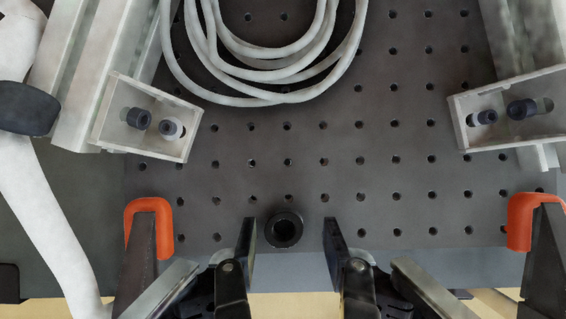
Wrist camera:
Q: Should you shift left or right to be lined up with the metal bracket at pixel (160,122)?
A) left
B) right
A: A
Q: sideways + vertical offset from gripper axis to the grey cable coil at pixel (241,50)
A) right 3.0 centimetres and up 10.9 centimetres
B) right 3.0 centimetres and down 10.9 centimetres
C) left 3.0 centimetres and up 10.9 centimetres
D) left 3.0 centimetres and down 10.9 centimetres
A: C
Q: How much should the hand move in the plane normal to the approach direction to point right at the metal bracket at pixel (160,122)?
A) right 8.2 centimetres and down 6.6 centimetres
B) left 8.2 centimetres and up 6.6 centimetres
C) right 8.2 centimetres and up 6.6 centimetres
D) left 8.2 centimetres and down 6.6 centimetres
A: B
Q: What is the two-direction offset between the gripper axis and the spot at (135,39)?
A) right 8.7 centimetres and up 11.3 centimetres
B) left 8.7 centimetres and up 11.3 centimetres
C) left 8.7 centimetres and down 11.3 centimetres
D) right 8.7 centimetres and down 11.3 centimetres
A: B
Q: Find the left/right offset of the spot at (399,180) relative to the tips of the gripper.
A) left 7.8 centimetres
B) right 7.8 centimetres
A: B
